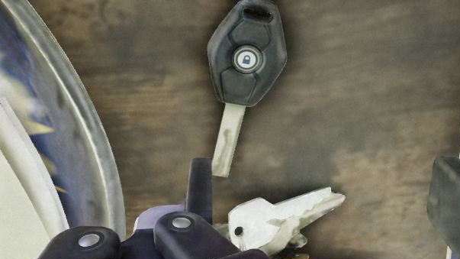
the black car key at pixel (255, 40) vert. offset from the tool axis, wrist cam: Up by 34 millimetres
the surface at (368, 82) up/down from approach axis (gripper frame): Up by 12 millimetres
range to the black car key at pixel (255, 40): 206 millimetres
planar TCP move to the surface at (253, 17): Left by 18 millimetres; up by 42 millimetres
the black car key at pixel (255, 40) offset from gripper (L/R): Left by 17 millimetres
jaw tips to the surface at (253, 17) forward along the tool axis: 60 millimetres
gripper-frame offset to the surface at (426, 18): Right by 56 millimetres; up by 40 millimetres; forward by 70 millimetres
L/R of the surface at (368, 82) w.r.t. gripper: Right
